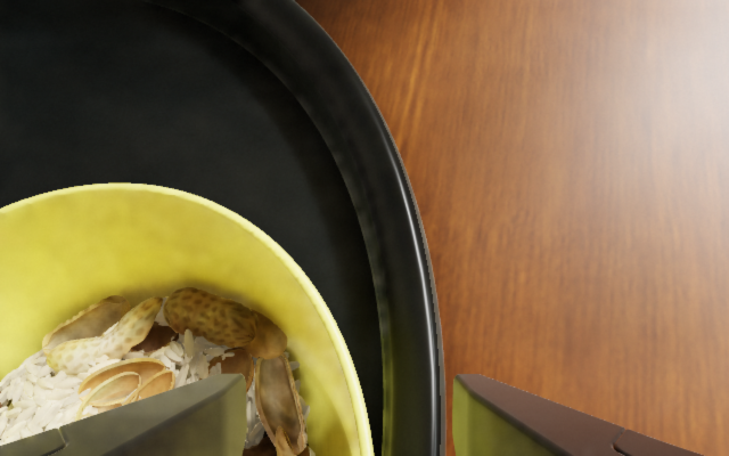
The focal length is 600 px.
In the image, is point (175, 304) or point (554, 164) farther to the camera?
point (554, 164)

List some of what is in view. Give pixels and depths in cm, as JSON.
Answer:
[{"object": "peanut shell", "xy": [230, 317], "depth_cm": 12.9}]

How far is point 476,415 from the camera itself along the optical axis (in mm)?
77

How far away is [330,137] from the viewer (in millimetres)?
167

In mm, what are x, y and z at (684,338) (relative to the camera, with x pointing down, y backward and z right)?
(24, -130, 69)

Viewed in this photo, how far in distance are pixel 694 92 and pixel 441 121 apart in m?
0.066

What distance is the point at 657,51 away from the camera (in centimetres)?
16.6

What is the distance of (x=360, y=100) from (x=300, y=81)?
3.3cm

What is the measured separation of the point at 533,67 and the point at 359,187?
6.6cm

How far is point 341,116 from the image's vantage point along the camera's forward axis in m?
0.152

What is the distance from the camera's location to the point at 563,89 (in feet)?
0.549

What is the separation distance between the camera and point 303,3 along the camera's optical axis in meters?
0.208

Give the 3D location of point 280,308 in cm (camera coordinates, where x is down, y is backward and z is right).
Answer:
(1.6, -12.2, -1.7)

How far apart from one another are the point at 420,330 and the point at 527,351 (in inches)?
1.29

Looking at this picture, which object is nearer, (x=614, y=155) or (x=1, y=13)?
(x=614, y=155)

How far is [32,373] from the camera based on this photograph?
0.452 feet

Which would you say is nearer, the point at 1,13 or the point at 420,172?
the point at 420,172

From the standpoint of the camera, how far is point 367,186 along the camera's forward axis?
0.462 feet
